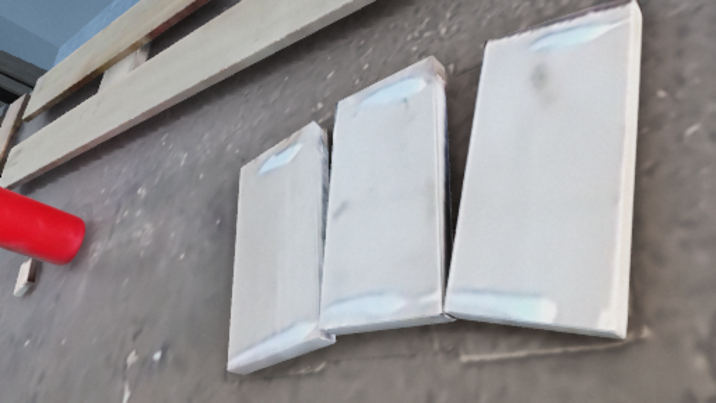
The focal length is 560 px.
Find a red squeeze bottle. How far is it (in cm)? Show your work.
Pixel: (24, 214)
Edges: (25, 255), (45, 204)
Span in the image = sqrt((45 - 25)^2 + (255 - 204)^2) = 55 px
Actual span ≈ 5.5 cm
Depth = focal length * actual span / span in the image = 560 * 5.5 / 55 = 56.0 cm
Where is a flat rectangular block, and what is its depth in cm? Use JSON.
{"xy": [281, 304], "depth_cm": 33.5}
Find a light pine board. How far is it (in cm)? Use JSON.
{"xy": [182, 67], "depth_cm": 54.1}
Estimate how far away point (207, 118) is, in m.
0.524
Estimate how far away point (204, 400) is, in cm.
37.4
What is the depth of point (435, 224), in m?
0.283
